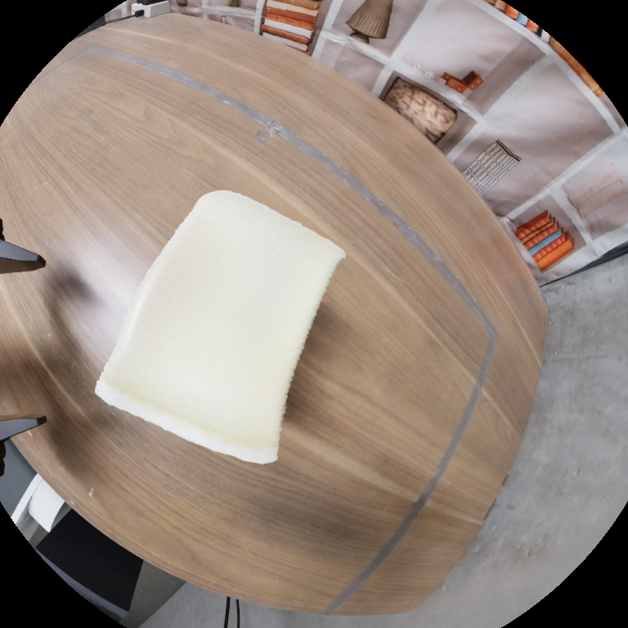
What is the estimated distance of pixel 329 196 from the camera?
0.255 meters

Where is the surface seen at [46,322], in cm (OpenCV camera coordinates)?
(-24.5, 0.8, 13.6)

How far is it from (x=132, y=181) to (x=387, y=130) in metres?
0.374

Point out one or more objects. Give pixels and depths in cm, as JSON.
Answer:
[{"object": "cream sponge", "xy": [217, 330], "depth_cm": 9.2}]

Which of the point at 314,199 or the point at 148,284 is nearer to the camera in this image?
the point at 148,284

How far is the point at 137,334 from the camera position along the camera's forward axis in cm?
7.6

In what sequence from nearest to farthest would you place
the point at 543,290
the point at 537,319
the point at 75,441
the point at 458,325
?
the point at 75,441 → the point at 458,325 → the point at 537,319 → the point at 543,290

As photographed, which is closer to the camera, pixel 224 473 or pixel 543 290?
pixel 224 473

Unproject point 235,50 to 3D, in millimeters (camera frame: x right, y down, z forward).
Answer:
(-145, -486, 263)

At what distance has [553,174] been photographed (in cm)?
26.1

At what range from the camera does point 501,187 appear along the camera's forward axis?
361 millimetres

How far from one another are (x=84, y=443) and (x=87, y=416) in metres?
0.027

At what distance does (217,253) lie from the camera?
9.6 centimetres

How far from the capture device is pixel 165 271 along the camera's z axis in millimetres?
84

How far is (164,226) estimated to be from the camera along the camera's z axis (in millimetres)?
192

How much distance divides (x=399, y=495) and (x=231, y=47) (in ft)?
2.461

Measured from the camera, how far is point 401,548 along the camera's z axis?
21.1 centimetres

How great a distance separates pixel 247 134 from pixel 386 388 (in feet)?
1.059
